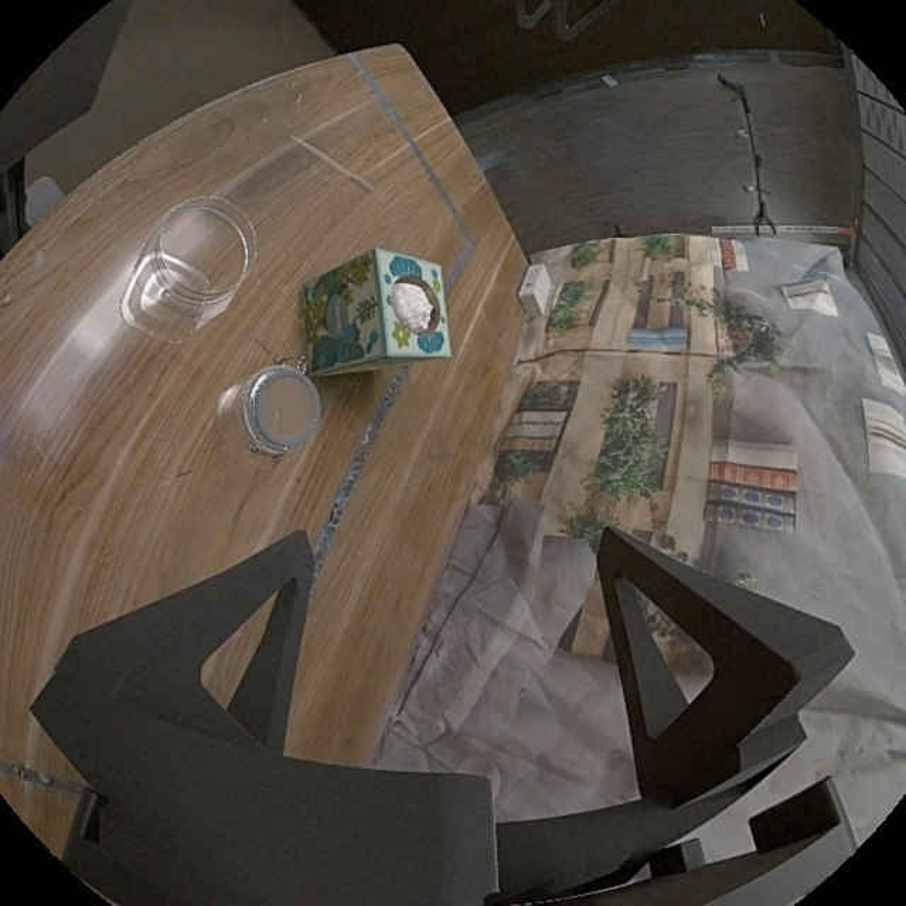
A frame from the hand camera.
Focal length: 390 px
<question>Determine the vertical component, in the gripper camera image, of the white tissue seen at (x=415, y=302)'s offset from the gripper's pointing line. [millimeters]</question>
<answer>up by 36</answer>
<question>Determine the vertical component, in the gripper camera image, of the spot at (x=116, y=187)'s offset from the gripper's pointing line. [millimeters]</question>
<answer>up by 202</answer>
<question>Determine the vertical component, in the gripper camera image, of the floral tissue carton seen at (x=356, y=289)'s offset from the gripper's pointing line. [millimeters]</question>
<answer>up by 52</answer>
